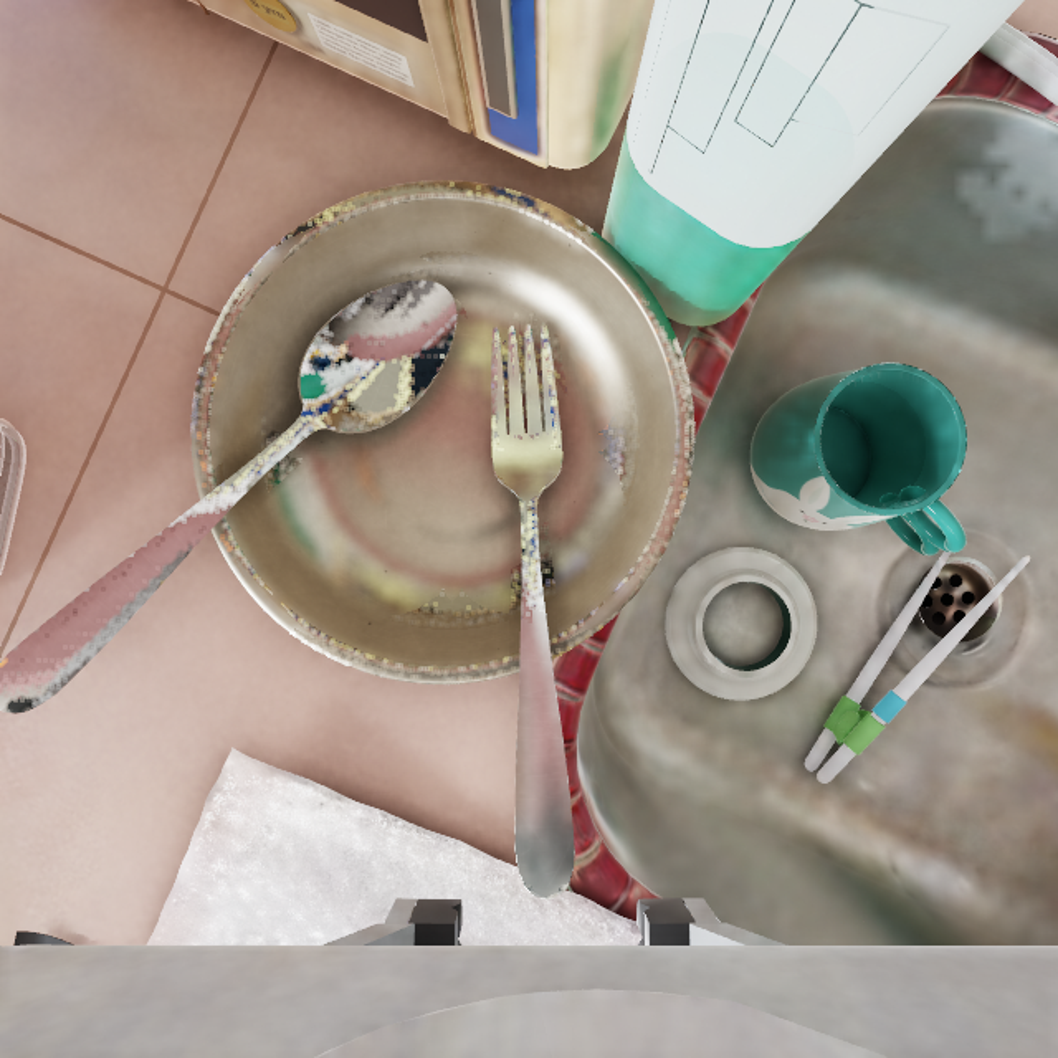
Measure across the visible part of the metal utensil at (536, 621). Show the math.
Real span: about 14.9 cm
Edge pixels: (526, 433), (553, 897)
Span in pixels = sqrt((553 - 526)^2 + (897 - 433)^2) = 465 px
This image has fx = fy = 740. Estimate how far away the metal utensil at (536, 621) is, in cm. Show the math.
Depth = focal length * real span / span in pixels = 740 * 14.9 / 465 = 23.7 cm
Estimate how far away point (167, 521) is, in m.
0.27
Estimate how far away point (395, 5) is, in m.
0.19
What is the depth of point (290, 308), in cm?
25.3
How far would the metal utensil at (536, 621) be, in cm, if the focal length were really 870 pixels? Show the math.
Depth = focal length * real span / span in pixels = 870 * 14.9 / 465 = 27.9 cm
